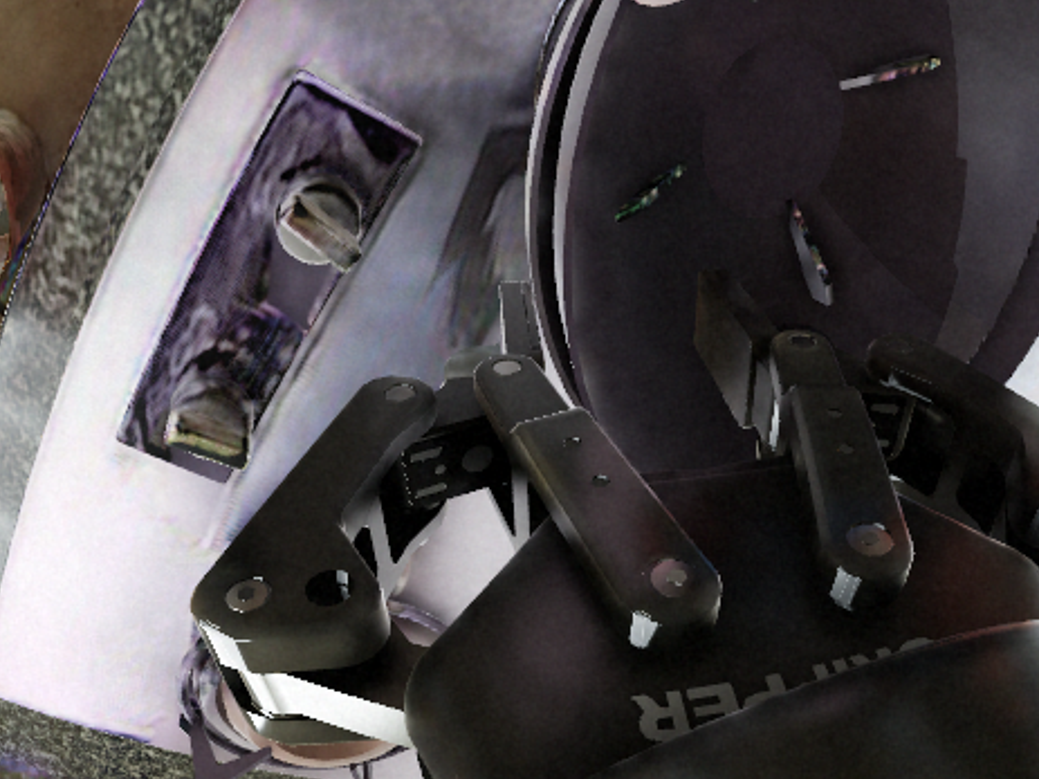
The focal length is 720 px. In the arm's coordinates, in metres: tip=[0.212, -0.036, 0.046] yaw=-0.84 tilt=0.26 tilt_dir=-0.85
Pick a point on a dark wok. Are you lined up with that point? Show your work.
Dark wok: pixel (1004, 61)
Going straight down, the gripper lands at: (567, 265)
Gap right in the image ≈ 0.266 m
Gap up in the image ≈ 0.048 m
Image right, in the arm's axes = (cos(yaw), sin(yaw)) = (cos(-0.84), sin(-0.84)) = (0.667, -0.745)
Image up, in the arm's axes = (-sin(yaw), cos(yaw)) = (0.745, 0.667)
Move = gap right × image right + gap up × image up = 0.266 × (0.667, -0.745) + 0.048 × (0.745, 0.667) = (0.213, -0.166) m
Goal = tip + move = (0.212, -0.036) + (0.213, -0.166) = (0.425, -0.202) m
Distance to move = √(0.213² + (-0.166)²) = 0.270 m
Lined up (within 0.02 m)? 0.270 ≥ 0.02, so no
